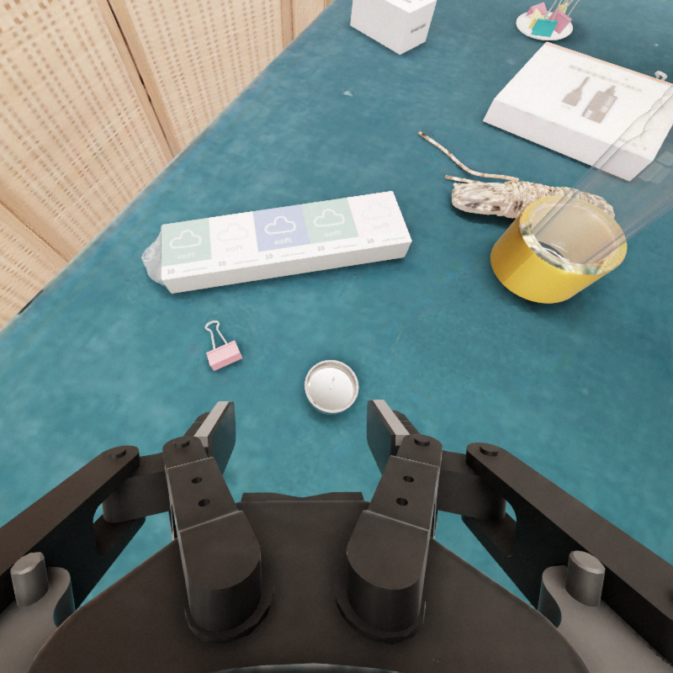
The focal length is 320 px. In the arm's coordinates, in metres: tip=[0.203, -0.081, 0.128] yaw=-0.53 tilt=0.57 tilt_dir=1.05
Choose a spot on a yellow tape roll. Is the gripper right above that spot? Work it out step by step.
Yellow tape roll: pixel (528, 269)
Spot straight below the gripper: (302, 446)
Error right in the picture ≈ 0.235 m
Error up in the picture ≈ 0.167 m
Picture right, in the arm's axes = (cos(yaw), sin(yaw)) = (cos(-0.53), sin(-0.53)) = (0.863, -0.506)
Picture up, in the arm's axes = (-sin(yaw), cos(yaw)) = (0.506, 0.863)
Move = error right × picture right + error up × picture up = 0.235 × (0.863, -0.506) + 0.167 × (0.506, 0.863) = (0.287, 0.025) m
Goal = tip + move = (0.203, -0.081) + (0.287, 0.025) = (0.490, -0.056) m
Distance to move = √(0.287² + 0.025²) = 0.288 m
Lined up (within 0.02 m)? 0.288 ≥ 0.02, so no
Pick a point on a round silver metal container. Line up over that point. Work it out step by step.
Round silver metal container: pixel (336, 380)
Spot straight below the gripper: (302, 446)
Error right in the picture ≈ 0.036 m
Error up in the picture ≈ 0.062 m
Picture right, in the arm's axes = (cos(yaw), sin(yaw)) = (cos(-0.53), sin(-0.53)) = (0.863, -0.506)
Picture up, in the arm's axes = (-sin(yaw), cos(yaw)) = (0.506, 0.863)
Move = error right × picture right + error up × picture up = 0.036 × (0.863, -0.506) + 0.062 × (0.506, 0.863) = (0.062, 0.035) m
Goal = tip + move = (0.203, -0.081) + (0.062, 0.035) = (0.265, -0.046) m
Distance to move = √(0.062² + 0.035²) = 0.071 m
Lined up before moving (within 0.02 m)? 0.071 ≥ 0.02, so no
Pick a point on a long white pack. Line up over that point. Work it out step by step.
Long white pack: pixel (214, 243)
Spot straight below the gripper: (302, 446)
Error right in the picture ≈ -0.096 m
Error up in the picture ≈ 0.216 m
Picture right, in the arm's axes = (cos(yaw), sin(yaw)) = (cos(-0.53), sin(-0.53)) = (0.863, -0.506)
Picture up, in the arm's axes = (-sin(yaw), cos(yaw)) = (0.506, 0.863)
Move = error right × picture right + error up × picture up = -0.096 × (0.863, -0.506) + 0.216 × (0.506, 0.863) = (0.026, 0.235) m
Goal = tip + move = (0.203, -0.081) + (0.026, 0.235) = (0.229, 0.154) m
Distance to move = √(0.026² + 0.235²) = 0.236 m
Lined up before moving (within 0.02 m)? 0.236 ≥ 0.02, so no
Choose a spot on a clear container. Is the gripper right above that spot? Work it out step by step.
Clear container: pixel (668, 172)
Spot straight below the gripper: (302, 446)
Error right in the picture ≈ 0.257 m
Error up in the picture ≈ 0.166 m
Picture right, in the arm's axes = (cos(yaw), sin(yaw)) = (cos(-0.53), sin(-0.53)) = (0.863, -0.506)
Picture up, in the arm's axes = (-sin(yaw), cos(yaw)) = (0.506, 0.863)
Move = error right × picture right + error up × picture up = 0.257 × (0.863, -0.506) + 0.166 × (0.506, 0.863) = (0.306, 0.013) m
Goal = tip + move = (0.203, -0.081) + (0.306, 0.013) = (0.509, -0.068) m
Distance to move = √(0.306² + 0.013²) = 0.306 m
Lined up (within 0.02 m)? 0.306 ≥ 0.02, so no
